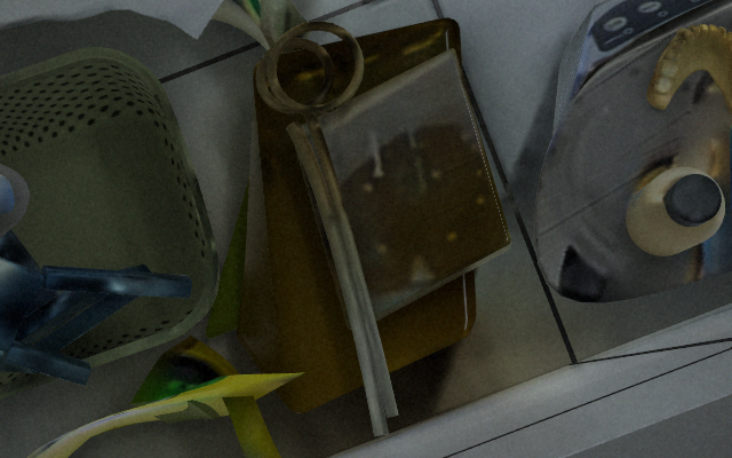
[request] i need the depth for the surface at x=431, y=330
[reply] 62.2 centimeters.
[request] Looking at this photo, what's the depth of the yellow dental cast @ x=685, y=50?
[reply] 58.9 centimeters.
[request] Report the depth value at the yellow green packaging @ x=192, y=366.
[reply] 62.5 centimeters.
